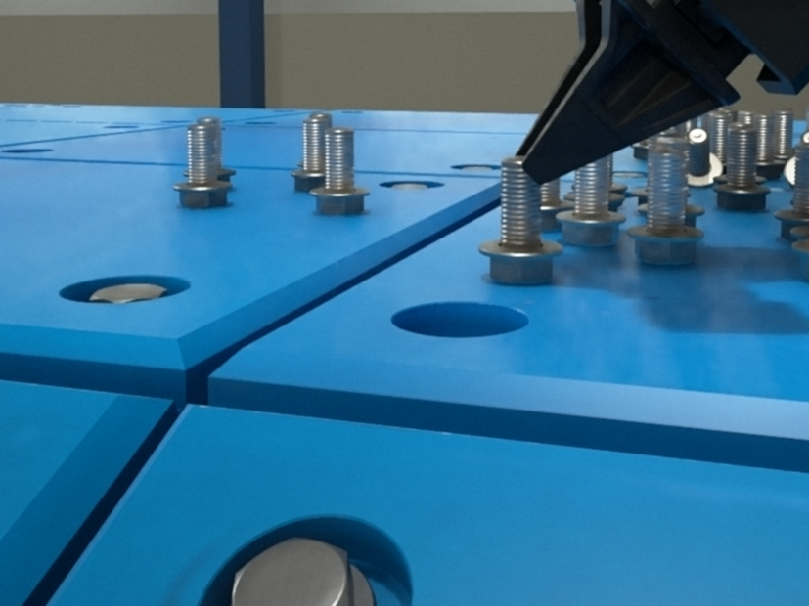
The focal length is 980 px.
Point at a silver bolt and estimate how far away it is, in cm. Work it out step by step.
Location: (518, 197)
Opposite edges: (520, 249), (521, 156)
Span in pixels = sqrt((521 - 520)^2 + (249 - 156)^2) = 93 px
Real span: about 3.6 cm
Depth = focal length * real span / span in pixels = 980 * 3.6 / 93 = 37.9 cm
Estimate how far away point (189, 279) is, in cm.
37.4
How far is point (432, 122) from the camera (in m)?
1.35
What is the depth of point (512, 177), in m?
0.37
